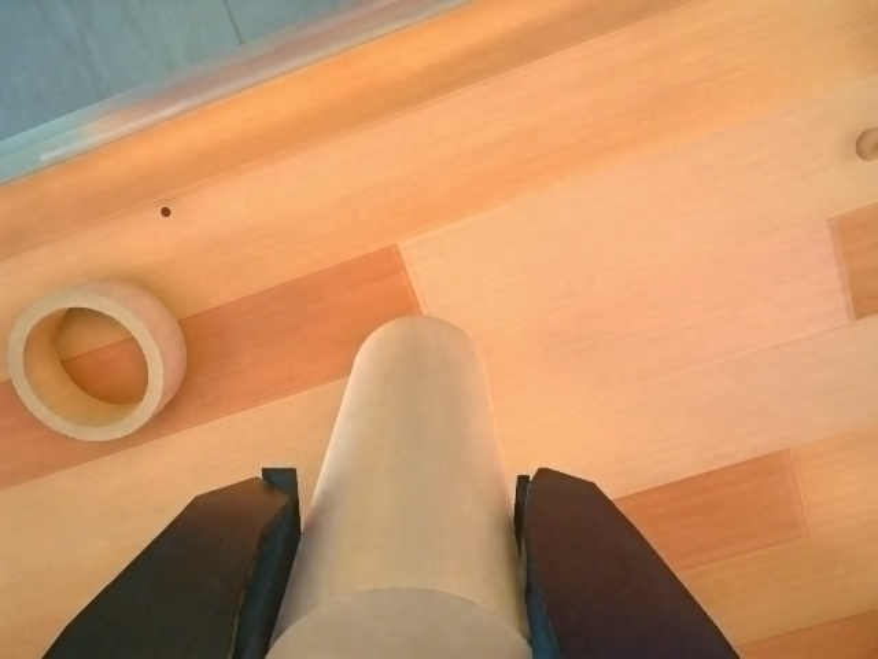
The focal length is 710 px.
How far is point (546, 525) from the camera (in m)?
0.079
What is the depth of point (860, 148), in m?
0.176
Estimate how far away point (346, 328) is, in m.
0.193
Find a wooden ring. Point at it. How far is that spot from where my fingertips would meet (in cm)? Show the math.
Where the fingertips would meet: pixel (411, 548), depth ≈ 9.6 cm
Wooden ring: pixel (74, 416), depth ≈ 18.9 cm
Forward = object depth - fingertip depth = 18.9 - 9.6 = 9.3 cm
Right of the fingertips ≈ -9.4 cm
Down from the fingertips ≈ -0.7 cm
Total distance = sqrt(forward^2 + right^2 + down^2) = sqrt(9.3^2 + (-9.4)^2 + (-0.7)^2) = 13.2 cm
